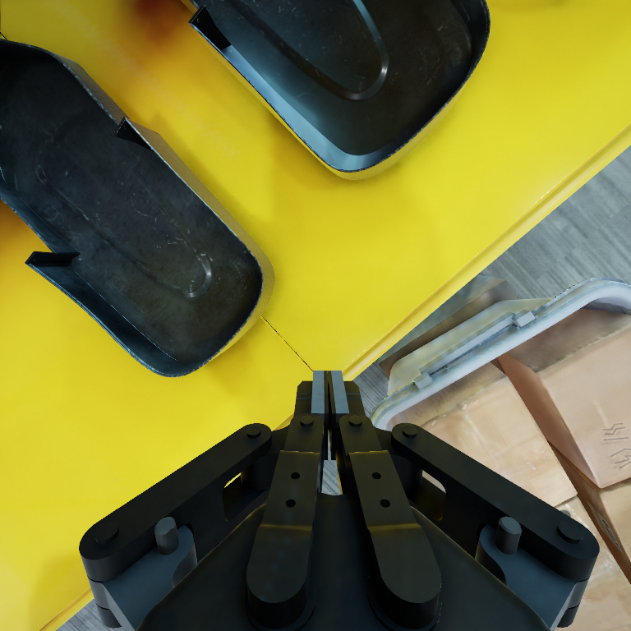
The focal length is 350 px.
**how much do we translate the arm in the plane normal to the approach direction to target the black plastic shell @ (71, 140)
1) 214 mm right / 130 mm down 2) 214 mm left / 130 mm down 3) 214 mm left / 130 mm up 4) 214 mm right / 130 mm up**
3)

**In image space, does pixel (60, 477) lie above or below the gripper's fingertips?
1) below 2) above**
1)

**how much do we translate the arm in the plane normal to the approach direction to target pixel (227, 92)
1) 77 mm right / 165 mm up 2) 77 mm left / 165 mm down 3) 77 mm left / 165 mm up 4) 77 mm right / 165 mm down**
3)

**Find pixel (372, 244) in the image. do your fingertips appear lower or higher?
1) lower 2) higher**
1)

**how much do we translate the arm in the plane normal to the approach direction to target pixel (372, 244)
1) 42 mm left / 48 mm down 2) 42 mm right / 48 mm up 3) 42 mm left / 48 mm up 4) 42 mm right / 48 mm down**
2)

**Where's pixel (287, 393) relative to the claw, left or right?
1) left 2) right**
1)

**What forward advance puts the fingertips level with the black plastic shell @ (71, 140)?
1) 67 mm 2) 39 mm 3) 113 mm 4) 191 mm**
4)

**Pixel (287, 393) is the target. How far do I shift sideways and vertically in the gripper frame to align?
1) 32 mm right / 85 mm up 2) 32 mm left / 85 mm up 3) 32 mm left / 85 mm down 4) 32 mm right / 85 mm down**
3)

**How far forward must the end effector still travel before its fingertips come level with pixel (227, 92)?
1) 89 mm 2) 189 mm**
2)

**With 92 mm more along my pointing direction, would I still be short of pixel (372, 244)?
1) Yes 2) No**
1)

